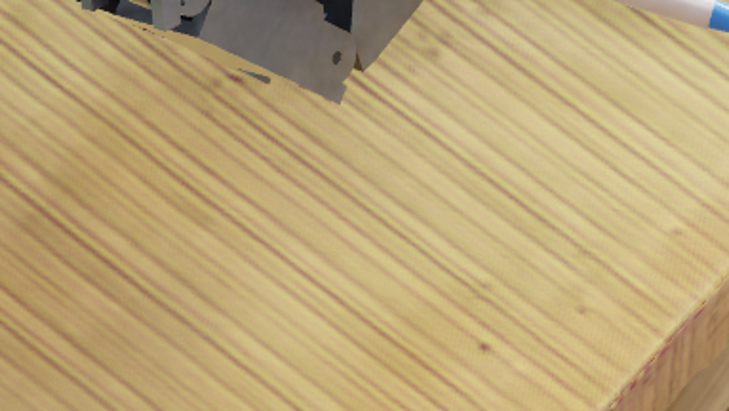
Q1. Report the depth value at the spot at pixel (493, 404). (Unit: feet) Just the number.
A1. 4.0

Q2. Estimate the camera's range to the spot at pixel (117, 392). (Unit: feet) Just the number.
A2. 4.0

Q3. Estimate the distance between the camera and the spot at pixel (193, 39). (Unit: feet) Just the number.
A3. 3.8

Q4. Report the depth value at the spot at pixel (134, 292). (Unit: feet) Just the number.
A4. 4.1

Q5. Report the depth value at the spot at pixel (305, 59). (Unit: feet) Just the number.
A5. 3.9

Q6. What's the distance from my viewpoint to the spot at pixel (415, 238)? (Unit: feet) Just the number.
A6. 4.1

